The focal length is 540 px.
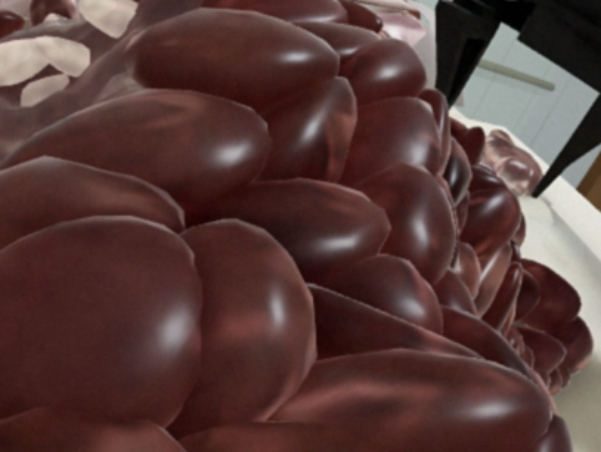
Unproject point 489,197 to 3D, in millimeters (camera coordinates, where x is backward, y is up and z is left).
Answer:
(-141, 7, -52)

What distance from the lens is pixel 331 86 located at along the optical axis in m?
0.097

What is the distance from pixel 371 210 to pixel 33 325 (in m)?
0.054

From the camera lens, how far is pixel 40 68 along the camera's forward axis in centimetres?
15.8

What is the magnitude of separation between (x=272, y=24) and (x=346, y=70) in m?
0.020

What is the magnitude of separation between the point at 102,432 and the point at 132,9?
0.471 ft

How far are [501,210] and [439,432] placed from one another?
4.17 inches

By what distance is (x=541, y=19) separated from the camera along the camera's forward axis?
0.233m

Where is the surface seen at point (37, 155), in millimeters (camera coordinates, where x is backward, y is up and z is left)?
(-72, 10, 39)

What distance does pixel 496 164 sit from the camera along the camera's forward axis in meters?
0.345

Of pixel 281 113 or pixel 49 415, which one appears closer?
pixel 49 415

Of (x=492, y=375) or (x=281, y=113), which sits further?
(x=281, y=113)

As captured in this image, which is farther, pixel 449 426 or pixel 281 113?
pixel 281 113

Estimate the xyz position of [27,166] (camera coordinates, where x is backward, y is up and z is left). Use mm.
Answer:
(-66, 7, 37)

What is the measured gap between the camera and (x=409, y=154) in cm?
9.9

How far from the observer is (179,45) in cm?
8.9

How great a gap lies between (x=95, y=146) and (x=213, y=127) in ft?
0.059

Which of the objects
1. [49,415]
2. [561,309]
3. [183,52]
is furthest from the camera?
[561,309]

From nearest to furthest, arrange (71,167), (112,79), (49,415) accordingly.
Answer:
1. (49,415)
2. (71,167)
3. (112,79)

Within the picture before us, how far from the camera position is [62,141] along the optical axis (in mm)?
73

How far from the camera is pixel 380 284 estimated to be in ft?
0.235

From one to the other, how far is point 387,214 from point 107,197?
1.72 inches

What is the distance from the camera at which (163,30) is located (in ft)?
0.308
